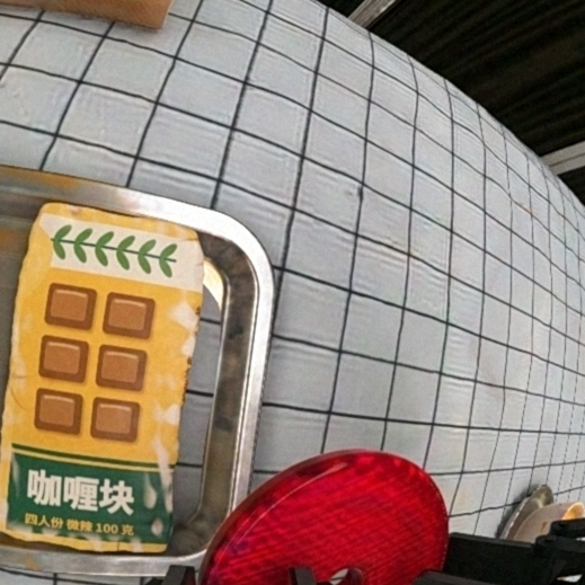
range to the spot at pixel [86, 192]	0.168 m
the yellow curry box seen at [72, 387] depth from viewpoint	0.147 m
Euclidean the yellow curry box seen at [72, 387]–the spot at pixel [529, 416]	0.398 m
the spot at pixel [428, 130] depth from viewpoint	0.314 m
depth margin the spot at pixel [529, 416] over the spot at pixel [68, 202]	0.184 m
